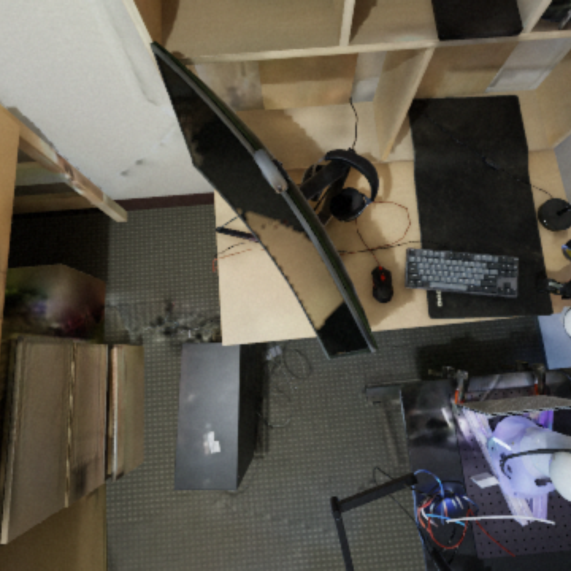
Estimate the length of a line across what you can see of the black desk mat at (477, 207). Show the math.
Physical span ≈ 40.4 cm
Edge pixels: (418, 214), (534, 201)
Apparent span = √((534 - 418)² + (214 - 201)²) = 117 px
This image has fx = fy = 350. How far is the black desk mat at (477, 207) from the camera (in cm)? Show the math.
Depth = focal length × physical span / apparent span = 350 × 40.4 / 117 = 120.9 cm
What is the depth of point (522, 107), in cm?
125.1
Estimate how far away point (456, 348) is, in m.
1.87
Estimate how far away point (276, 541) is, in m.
1.68
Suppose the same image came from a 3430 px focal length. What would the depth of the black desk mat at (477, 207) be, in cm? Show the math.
Depth = focal length × physical span / apparent span = 3430 × 40.4 / 117 = 1184.4 cm
